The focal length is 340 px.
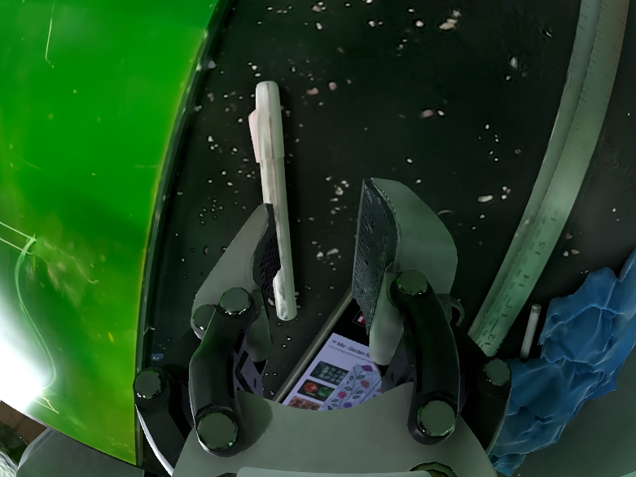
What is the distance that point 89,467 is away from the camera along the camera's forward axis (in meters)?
0.30

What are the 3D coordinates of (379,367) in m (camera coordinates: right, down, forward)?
(0.020, 0.043, 0.109)

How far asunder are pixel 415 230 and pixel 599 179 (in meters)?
0.21

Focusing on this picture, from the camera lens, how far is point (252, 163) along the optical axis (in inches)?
6.99

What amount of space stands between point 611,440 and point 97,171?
0.69 metres

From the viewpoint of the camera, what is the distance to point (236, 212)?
0.612 feet

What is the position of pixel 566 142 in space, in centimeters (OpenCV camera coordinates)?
(15.6, -6.1, 17.2)

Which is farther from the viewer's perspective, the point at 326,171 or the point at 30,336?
the point at 30,336

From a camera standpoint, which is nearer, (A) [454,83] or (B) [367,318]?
(B) [367,318]

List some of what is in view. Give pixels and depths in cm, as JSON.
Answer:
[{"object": "blue cloth", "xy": [601, 313], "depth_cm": 21.3}, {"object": "long ruler", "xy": [552, 156], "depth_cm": 17.7}]

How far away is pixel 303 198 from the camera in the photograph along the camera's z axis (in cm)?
18.5

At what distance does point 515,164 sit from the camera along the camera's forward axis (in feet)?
0.59

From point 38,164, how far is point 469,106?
0.26m

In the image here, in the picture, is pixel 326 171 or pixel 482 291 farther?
pixel 482 291

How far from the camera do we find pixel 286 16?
151 mm

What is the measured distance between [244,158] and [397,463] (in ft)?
0.52

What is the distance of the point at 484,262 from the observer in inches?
8.00

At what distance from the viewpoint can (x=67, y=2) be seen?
0.13 meters
